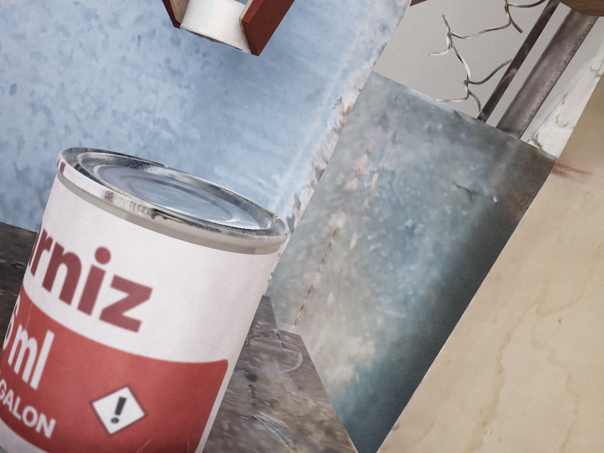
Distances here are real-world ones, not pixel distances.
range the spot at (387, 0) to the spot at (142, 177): 17in
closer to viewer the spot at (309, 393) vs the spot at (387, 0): the spot at (309, 393)
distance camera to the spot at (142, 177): 14in
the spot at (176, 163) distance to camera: 27in
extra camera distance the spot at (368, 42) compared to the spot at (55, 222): 16in
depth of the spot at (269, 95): 27in
